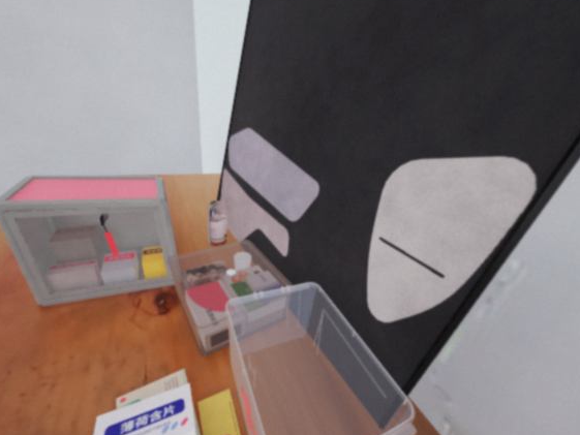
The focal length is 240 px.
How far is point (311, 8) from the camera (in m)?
0.552
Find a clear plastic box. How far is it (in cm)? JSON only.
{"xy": [303, 428], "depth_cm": 40.1}
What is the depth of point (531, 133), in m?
0.263
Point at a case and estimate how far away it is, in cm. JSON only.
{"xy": [85, 257], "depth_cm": 54.7}
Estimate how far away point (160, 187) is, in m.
0.617
